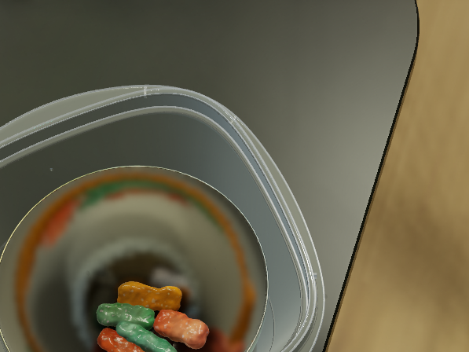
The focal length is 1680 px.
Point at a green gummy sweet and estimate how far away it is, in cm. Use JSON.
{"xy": [144, 314], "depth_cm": 80.1}
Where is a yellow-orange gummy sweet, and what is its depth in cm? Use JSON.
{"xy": [166, 294], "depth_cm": 80.2}
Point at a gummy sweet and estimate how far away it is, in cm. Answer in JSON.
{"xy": [180, 325], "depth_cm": 79.4}
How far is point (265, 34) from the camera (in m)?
0.884
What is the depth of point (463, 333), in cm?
160.4
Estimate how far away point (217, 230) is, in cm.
79.3
